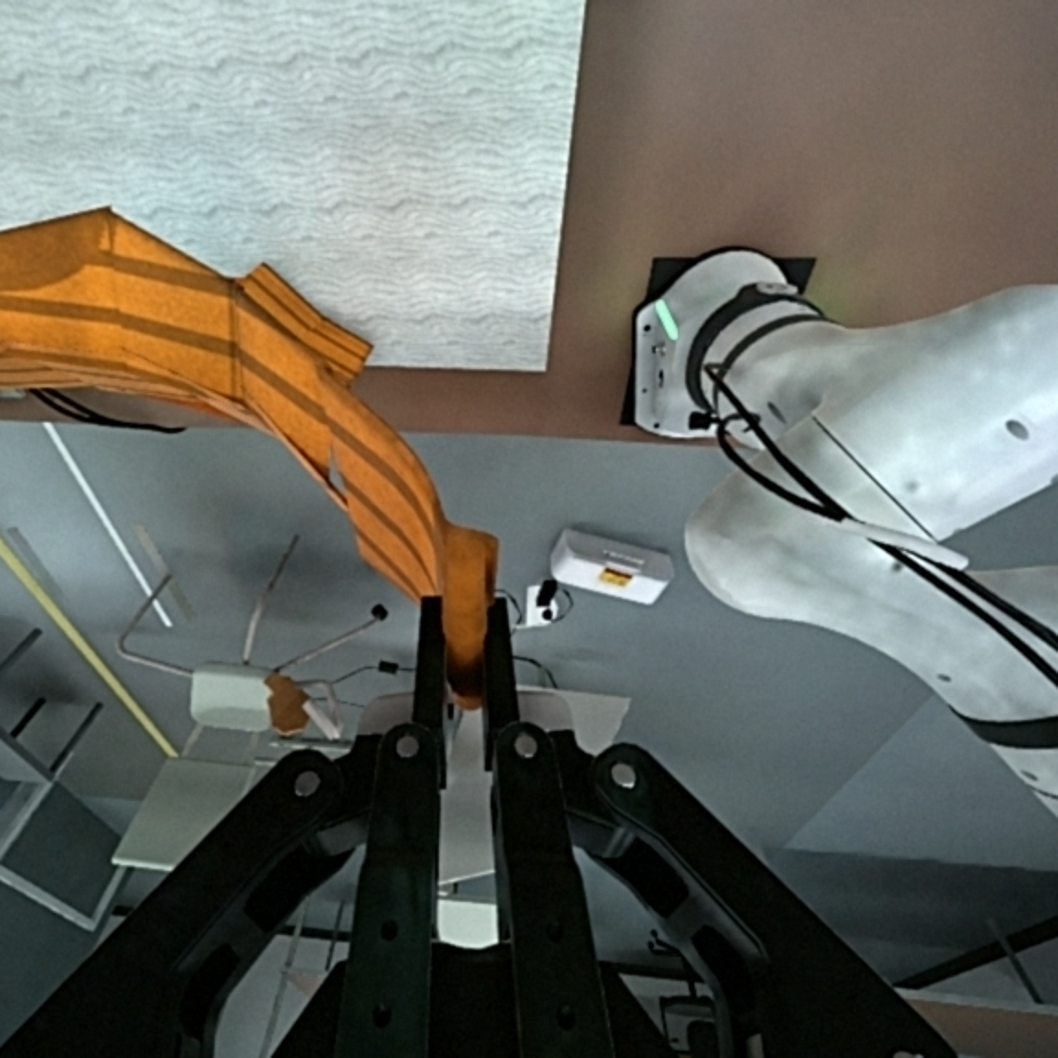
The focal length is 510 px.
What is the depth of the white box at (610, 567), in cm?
166.7
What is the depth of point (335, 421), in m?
0.188
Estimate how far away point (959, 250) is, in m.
0.537
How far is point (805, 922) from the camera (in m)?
0.078
